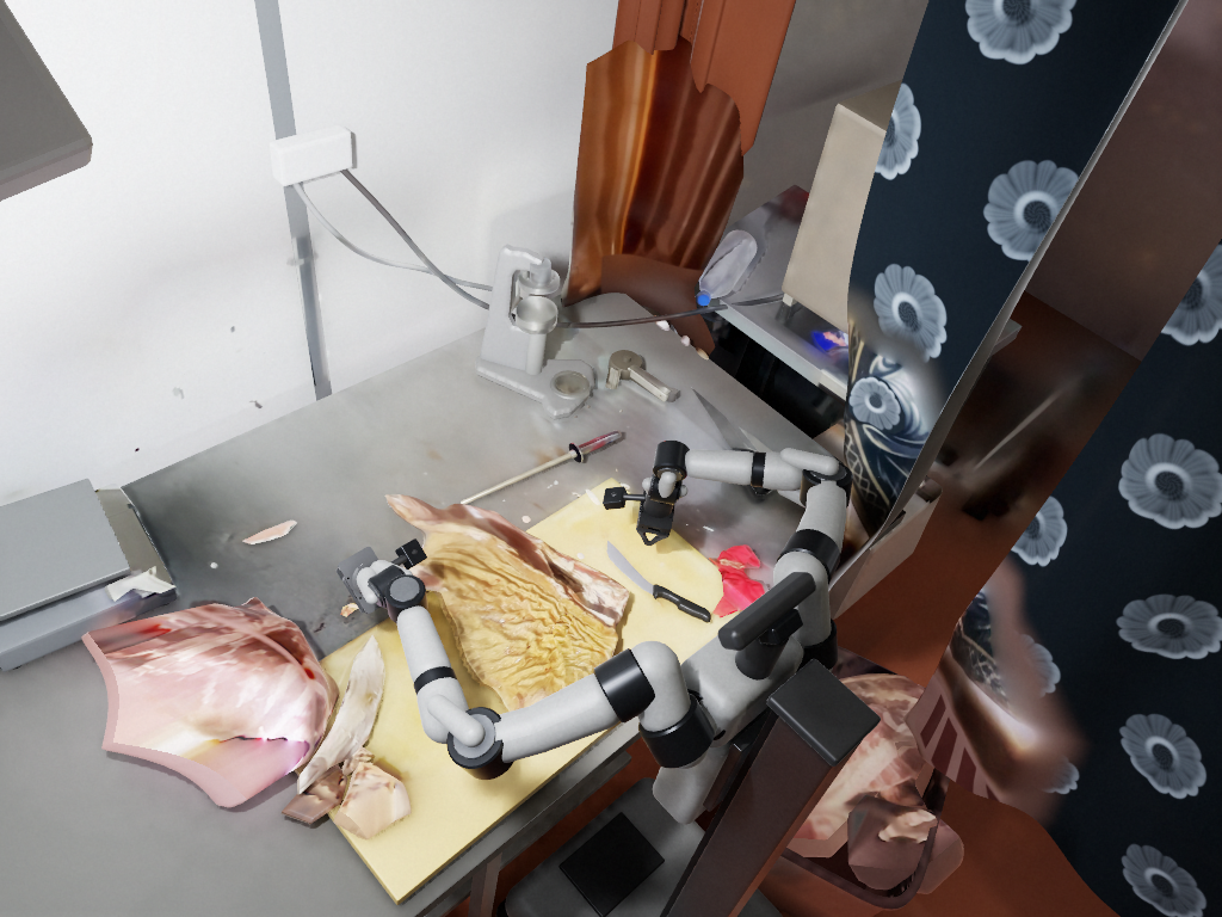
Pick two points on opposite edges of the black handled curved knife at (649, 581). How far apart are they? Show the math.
True span ≈ 25.8 cm
Edges: (607, 552), (708, 623)
Span in the image = sqrt((708 - 607)^2 + (623 - 552)^2) = 123 px
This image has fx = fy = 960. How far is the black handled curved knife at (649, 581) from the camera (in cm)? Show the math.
Depth = focal length * true span / span in the image = 960 * 25.8 / 123 = 201.4 cm
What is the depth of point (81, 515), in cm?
179.5
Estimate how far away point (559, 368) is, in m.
2.404
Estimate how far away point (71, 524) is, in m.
1.777
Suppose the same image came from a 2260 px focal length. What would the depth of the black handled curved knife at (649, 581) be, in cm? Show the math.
Depth = focal length * true span / span in the image = 2260 * 25.8 / 123 = 474.0 cm
